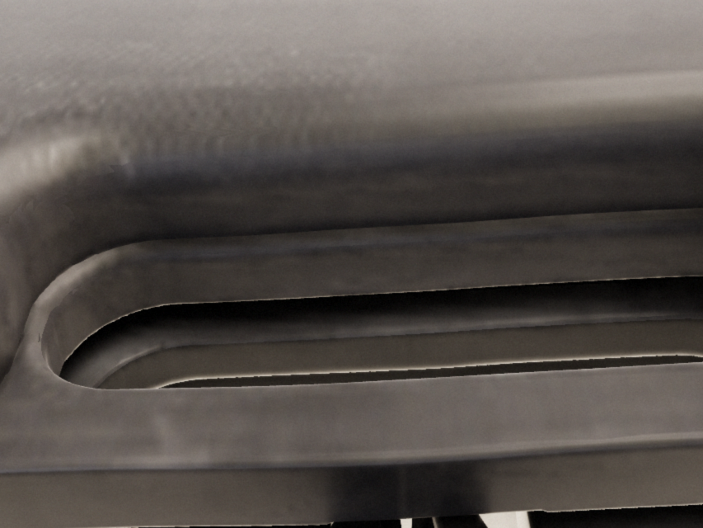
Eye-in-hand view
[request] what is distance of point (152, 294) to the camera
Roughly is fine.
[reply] Along the camera's viewing axis, point (152, 294) is 13 centimetres out.
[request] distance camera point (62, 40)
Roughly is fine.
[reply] Measured from the camera, point (62, 40) is 14 centimetres away.
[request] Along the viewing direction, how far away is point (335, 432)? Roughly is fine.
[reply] The camera sees point (335, 432) at a depth of 10 centimetres.
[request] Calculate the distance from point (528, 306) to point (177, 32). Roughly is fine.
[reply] The direct distance between point (528, 306) and point (177, 32) works out to 6 centimetres.
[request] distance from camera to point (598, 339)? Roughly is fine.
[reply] Point (598, 339) has a depth from the camera of 14 centimetres.
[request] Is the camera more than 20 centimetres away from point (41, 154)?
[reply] no
